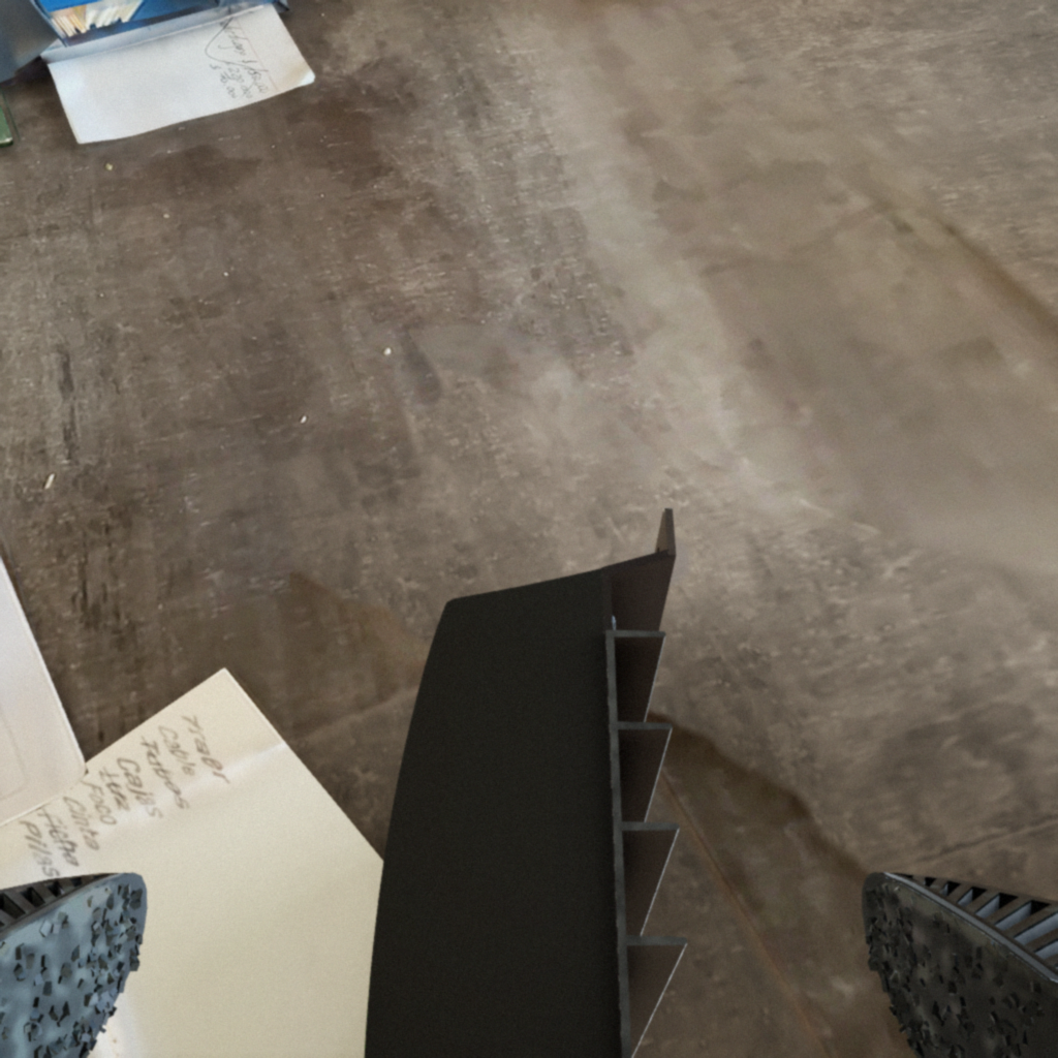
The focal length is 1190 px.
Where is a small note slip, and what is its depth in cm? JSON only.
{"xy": [144, 69], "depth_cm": 49.6}
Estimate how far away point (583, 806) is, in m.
0.205
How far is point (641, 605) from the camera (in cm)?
24.7
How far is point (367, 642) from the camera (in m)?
0.345
